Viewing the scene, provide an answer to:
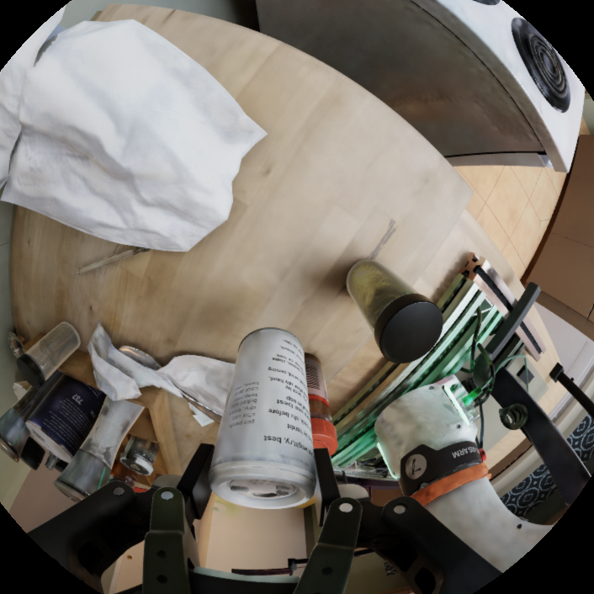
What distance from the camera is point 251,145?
0.17 meters

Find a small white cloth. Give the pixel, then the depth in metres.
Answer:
[207, 373], 0.292 metres

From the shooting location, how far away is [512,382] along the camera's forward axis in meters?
0.32

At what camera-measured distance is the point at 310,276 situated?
24.6cm

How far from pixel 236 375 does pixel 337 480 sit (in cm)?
55.3

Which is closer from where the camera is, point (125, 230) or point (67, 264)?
point (125, 230)

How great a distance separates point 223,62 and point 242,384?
0.27 metres

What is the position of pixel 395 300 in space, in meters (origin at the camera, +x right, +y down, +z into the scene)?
(0.065, 0.003, 0.155)

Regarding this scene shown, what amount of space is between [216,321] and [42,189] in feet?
0.72

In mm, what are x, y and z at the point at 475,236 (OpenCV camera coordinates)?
(263, -85, 290)

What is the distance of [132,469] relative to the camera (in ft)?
0.84

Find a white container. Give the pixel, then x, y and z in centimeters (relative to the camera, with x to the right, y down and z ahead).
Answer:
[255, 415], at (-1.9, 5.5, 10.5)

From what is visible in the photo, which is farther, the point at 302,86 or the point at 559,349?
the point at 559,349

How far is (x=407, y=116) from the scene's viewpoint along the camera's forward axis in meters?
0.45

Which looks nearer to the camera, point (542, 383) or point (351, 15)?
point (351, 15)

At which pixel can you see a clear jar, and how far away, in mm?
[39, 366], 175 mm

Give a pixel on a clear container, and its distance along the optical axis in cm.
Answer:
(373, 289), 18.6 cm

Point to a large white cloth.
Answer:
(76,127)

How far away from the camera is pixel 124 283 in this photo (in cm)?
23.5

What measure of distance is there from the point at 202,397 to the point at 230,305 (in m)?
0.15

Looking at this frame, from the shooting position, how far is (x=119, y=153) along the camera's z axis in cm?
10.3

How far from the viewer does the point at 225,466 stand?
0.268 ft
